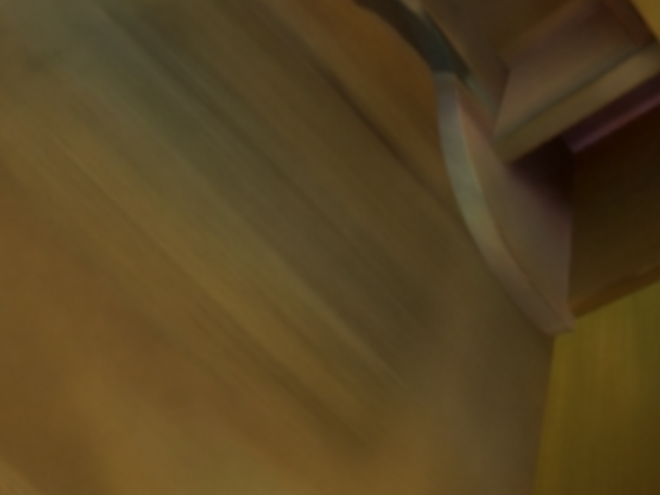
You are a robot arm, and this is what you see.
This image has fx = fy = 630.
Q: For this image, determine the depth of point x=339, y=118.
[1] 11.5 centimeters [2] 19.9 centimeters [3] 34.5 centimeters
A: 3
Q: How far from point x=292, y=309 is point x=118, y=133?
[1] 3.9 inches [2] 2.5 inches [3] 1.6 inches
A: 1
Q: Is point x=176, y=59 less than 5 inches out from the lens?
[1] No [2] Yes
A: 1
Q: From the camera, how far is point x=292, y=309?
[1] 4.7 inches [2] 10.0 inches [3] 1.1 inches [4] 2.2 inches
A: 2
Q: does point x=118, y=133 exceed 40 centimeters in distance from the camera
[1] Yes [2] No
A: 2
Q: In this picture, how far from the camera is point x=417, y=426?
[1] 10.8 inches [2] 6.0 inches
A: 1
